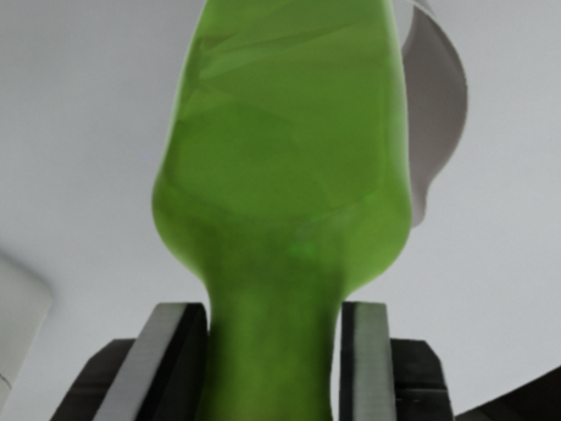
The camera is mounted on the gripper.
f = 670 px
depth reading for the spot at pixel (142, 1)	28 cm
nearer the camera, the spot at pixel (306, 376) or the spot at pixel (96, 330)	the spot at pixel (306, 376)
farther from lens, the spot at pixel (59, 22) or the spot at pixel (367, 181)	the spot at pixel (59, 22)
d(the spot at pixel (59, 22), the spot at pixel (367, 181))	23 cm
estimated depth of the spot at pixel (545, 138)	31 cm
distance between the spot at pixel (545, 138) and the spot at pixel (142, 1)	19 cm
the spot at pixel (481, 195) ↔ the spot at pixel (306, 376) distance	26 cm
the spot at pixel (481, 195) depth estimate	33 cm
